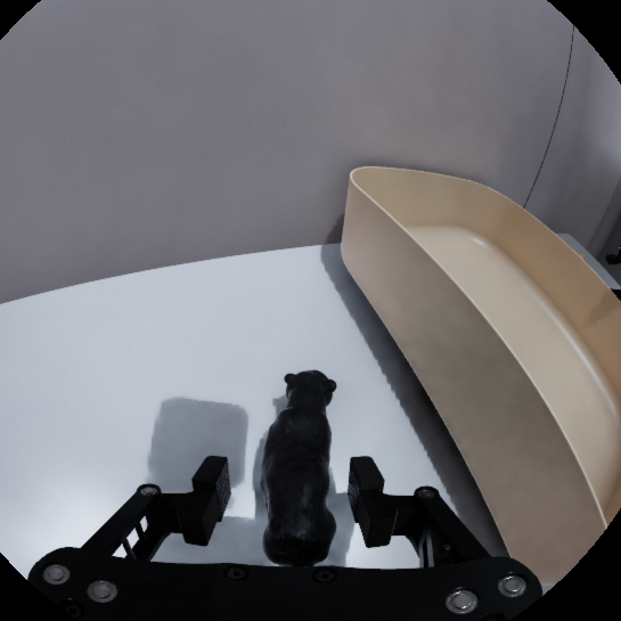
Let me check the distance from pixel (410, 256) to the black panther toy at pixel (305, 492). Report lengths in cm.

11.6

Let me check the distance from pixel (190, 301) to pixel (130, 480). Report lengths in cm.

12.9

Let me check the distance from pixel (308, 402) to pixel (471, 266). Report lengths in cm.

26.2

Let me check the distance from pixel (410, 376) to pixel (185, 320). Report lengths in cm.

15.7

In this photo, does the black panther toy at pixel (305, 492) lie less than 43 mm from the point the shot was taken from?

Nope

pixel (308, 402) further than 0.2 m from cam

Nope

